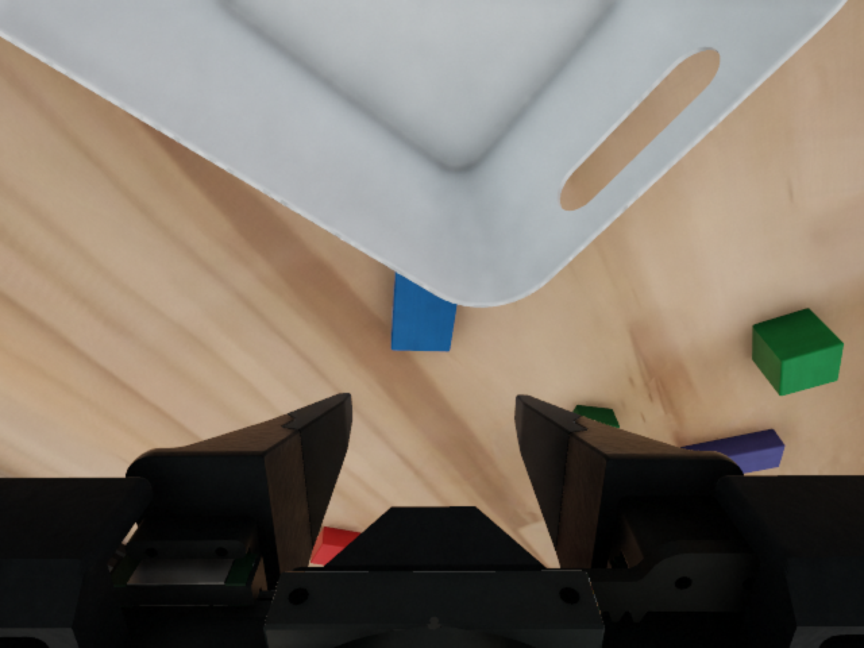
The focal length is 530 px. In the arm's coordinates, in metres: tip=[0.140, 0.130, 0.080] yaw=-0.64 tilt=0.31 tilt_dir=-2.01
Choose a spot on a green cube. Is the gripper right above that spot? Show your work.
Green cube: at (790, 340)
Going straight down, the gripper lands at: (421, 272)
Error right in the picture ≈ 0.193 m
Error up in the picture ≈ -0.050 m
Picture right, in the arm's axes = (cos(yaw), sin(yaw)) = (cos(-0.64), sin(-0.64)) = (0.802, -0.597)
Picture up, in the arm's axes = (-sin(yaw), cos(yaw)) = (0.597, 0.802)
Move = error right × picture right + error up × picture up = 0.193 × (0.802, -0.597) + (-0.050) × (0.597, 0.802) = (0.125, -0.155) m
Goal = tip + move = (0.140, 0.130) + (0.125, -0.155) = (0.265, -0.025) m
Length of the move = √(0.125² + (-0.155)²) = 0.199 m
Lined up (within 0.02 m)? 0.199 ≥ 0.02, so no
